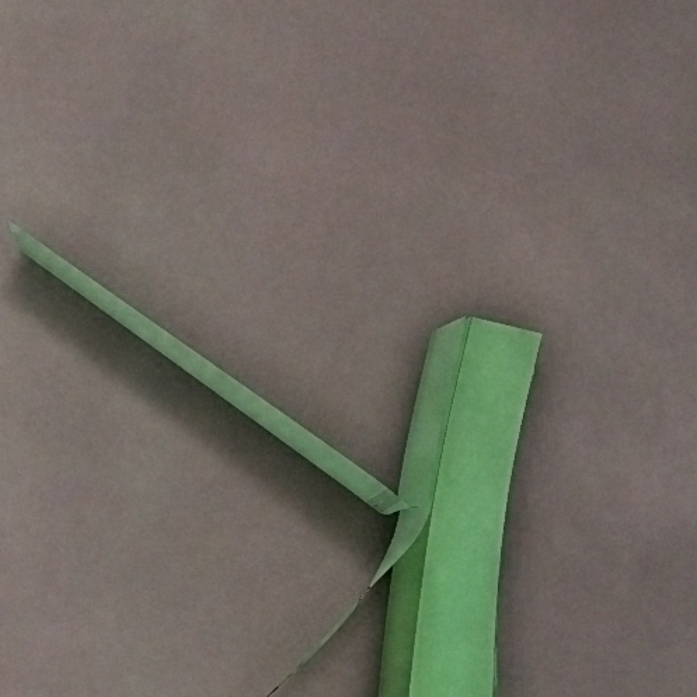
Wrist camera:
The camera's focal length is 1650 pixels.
Judge whether the spot at (553, 638) lies more than 4 in away from the camera.
Answer:
yes
Please report the distance between the lens and the spot at (213, 324). In inches, please.
Answer:
7.7 in
What distance is there between the spot at (519, 579) and the spot at (314, 84) in inches?
Answer:
2.5 in
In the actual world, the spot at (213, 324) is how far from the spot at (307, 508) in inches?
Answer:
1.0 in
Give me the range from the camera to the spot at (307, 508). In inches, please.
Answer:
7.6 in
What is the true 3D distance from the spot at (52, 24) to the spot at (553, 638) in inches?
Answer:
3.7 in
Along the viewing direction, how far away is the spot at (314, 84) in inches?
Answer:
7.8 in
